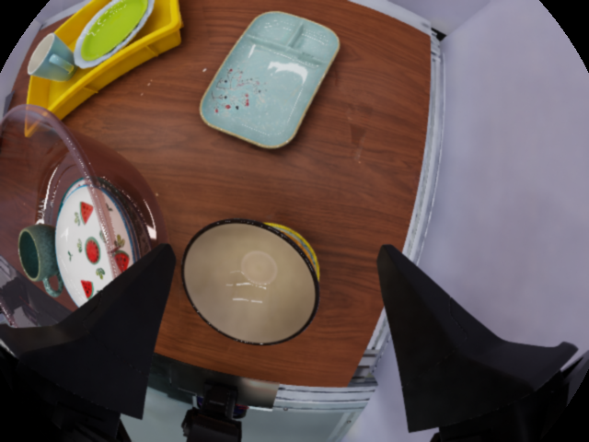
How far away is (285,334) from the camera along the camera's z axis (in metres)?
0.197

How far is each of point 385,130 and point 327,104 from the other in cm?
9.2

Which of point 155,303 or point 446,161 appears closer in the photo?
point 155,303

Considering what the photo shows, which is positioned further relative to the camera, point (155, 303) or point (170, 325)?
point (170, 325)

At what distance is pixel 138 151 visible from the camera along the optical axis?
272mm

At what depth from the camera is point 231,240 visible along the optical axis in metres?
0.212

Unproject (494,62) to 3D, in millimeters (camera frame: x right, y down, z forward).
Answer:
(311, -246, 190)

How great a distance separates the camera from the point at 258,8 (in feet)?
0.839

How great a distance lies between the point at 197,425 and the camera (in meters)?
0.199

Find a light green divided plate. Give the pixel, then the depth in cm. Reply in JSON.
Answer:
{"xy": [252, 97], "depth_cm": 27.0}

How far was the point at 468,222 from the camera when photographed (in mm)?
258

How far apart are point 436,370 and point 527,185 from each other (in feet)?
0.884

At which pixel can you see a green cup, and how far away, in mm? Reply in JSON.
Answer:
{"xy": [46, 268], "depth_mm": 208}

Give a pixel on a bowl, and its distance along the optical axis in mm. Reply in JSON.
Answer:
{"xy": [265, 274], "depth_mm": 235}

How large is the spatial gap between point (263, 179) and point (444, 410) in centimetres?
28.9

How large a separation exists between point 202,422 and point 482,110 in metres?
0.619

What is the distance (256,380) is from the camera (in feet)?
1.079

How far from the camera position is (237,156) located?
0.938 feet

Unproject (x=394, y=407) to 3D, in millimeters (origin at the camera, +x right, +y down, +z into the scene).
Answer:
(176, 328, 277)
